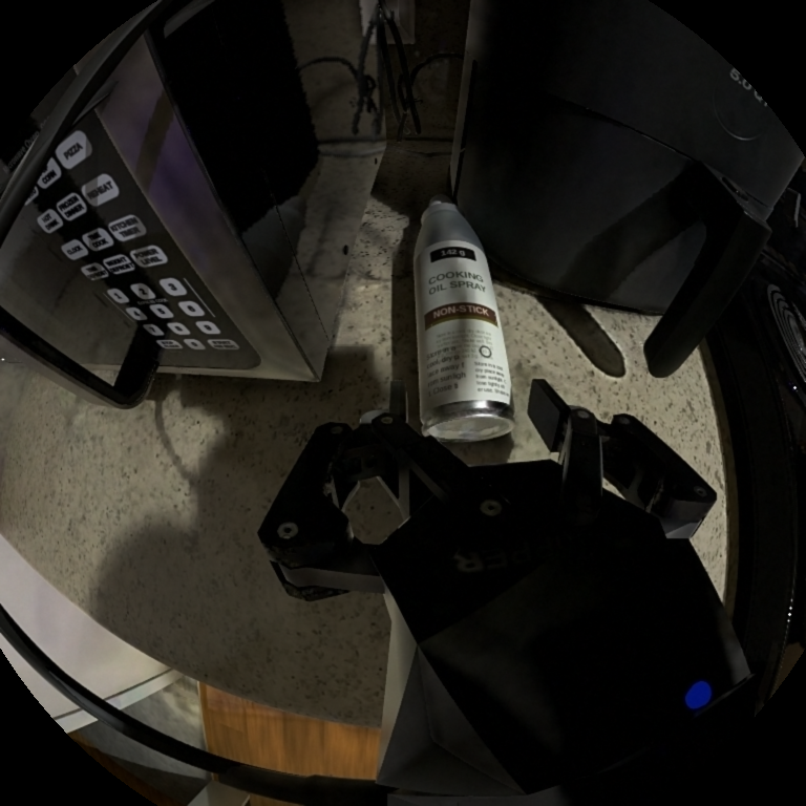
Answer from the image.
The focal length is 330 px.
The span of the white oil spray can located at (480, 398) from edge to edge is 5 cm.
